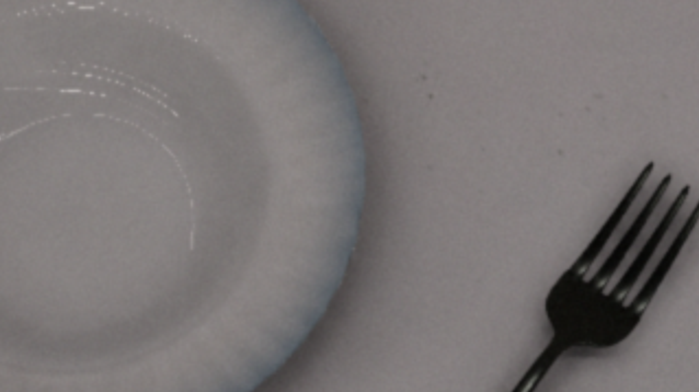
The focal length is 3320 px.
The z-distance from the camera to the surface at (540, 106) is 105.4 centimetres.
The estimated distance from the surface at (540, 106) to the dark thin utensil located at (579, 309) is 7.2 centimetres.
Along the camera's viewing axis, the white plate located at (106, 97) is 105.5 centimetres out.
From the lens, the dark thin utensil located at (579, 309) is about 102.2 centimetres away.
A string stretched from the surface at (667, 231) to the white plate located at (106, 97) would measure 18.2 centimetres.
